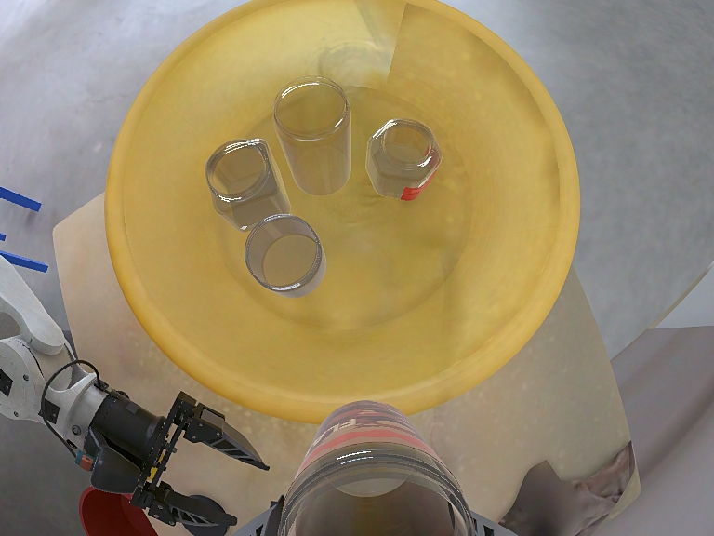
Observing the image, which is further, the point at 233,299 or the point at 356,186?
the point at 356,186

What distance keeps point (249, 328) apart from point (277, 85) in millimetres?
318

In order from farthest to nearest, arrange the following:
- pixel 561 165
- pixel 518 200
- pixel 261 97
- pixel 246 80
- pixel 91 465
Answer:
pixel 261 97, pixel 246 80, pixel 518 200, pixel 561 165, pixel 91 465

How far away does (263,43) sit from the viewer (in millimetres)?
366

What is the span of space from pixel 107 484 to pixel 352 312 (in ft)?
1.021

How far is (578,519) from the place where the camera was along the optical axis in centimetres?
34.1

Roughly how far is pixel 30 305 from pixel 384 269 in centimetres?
39.7

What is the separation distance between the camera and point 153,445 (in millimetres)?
251

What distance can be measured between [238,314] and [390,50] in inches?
14.61

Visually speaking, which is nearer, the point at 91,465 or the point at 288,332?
the point at 91,465

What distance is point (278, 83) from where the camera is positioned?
16.63 inches

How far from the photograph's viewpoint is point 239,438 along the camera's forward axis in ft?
0.975

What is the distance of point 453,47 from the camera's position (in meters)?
0.355

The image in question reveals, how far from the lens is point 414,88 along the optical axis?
42.8cm

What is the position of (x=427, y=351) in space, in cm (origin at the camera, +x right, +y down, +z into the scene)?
(6.3, 7.5, 30.7)

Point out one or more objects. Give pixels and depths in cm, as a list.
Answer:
- grey cloth [562,511]: 34.8 cm
- square jar [230,181]: 41.7 cm

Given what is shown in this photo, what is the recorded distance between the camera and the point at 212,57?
34.0 centimetres

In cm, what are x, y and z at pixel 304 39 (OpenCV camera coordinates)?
(-6.7, -29.1, 38.2)
